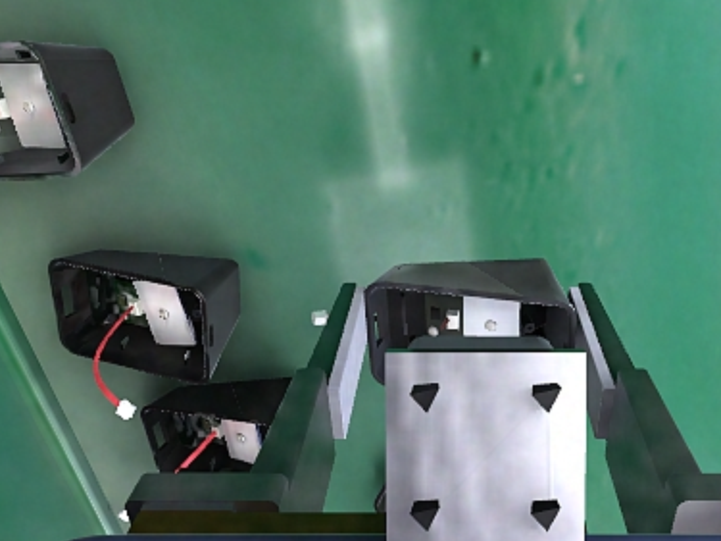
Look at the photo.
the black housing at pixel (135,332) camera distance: 25.9 centimetres
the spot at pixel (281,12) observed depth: 21.4 centimetres
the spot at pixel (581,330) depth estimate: 16.0 centimetres
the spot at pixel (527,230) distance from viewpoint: 25.5 centimetres
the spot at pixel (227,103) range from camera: 22.7 centimetres
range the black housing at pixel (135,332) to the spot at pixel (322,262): 8.0 centimetres
